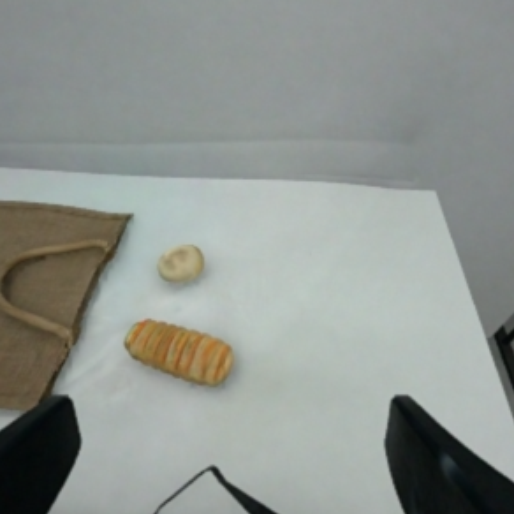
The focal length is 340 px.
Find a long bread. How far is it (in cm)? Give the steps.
Position in the image: (155, 344)
Edges: (125, 337), (232, 367)
Span in the image = √((232 − 125)² + (367 − 337)²) = 111 px
Physical span ≈ 15.0 cm
Depth = focal length × physical span ÷ span in the image = 340 × 15.0 ÷ 111 = 45.9 cm
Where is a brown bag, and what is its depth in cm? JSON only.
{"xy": [6, 356], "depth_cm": 45.5}
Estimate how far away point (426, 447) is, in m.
0.084
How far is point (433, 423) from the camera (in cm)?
9.1
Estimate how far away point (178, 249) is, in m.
0.539
